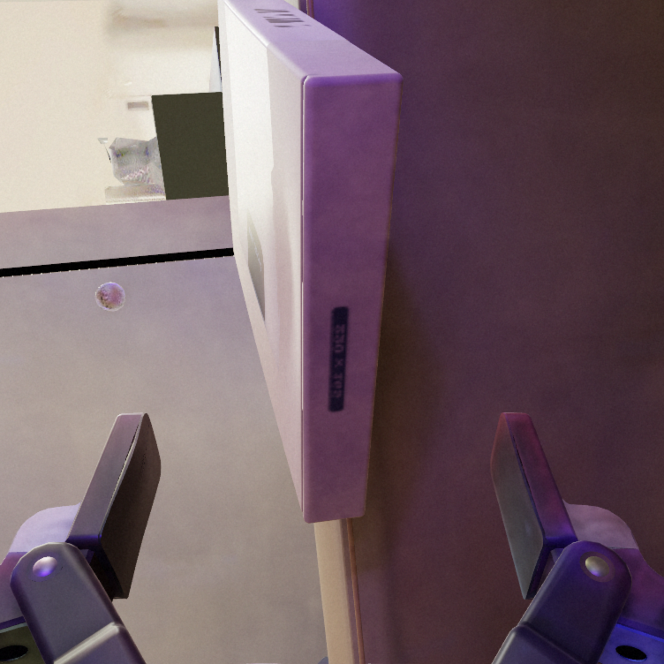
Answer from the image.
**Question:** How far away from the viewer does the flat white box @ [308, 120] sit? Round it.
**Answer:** 5 in, roughly.

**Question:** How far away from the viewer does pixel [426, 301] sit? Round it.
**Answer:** 11 in, roughly.

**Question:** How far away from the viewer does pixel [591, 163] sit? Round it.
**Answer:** 11 in, roughly.

